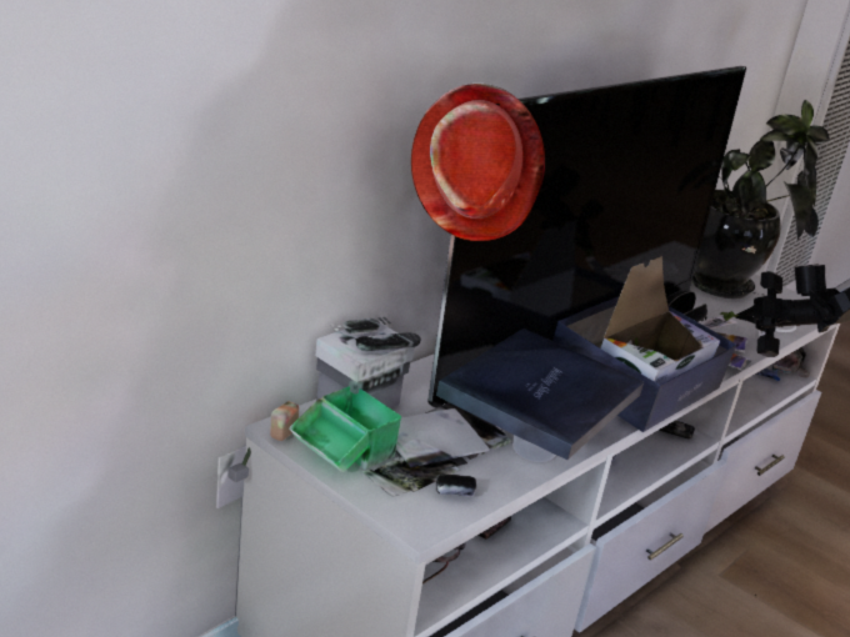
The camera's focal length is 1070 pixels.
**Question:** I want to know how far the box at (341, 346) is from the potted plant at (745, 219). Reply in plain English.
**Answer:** Straight-line distance, the box at (341, 346) to the potted plant at (745, 219): 122cm.

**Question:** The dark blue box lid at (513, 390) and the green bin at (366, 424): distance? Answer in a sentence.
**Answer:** The dark blue box lid at (513, 390) and the green bin at (366, 424) sit about 28cm from each other.

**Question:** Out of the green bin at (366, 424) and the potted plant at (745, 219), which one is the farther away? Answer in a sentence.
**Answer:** When the green bin at (366, 424) and the potted plant at (745, 219) are compared by camera distance, the farther is the potted plant.

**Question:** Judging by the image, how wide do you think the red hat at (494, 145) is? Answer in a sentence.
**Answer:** Width-wise, the red hat at (494, 145) comes in at 23cm.

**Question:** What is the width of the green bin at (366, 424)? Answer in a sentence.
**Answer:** The real width of the green bin at (366, 424) is roughly 17cm.

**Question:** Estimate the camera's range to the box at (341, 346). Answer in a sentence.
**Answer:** Judging by eye, the box at (341, 346) is 197cm from the camera.

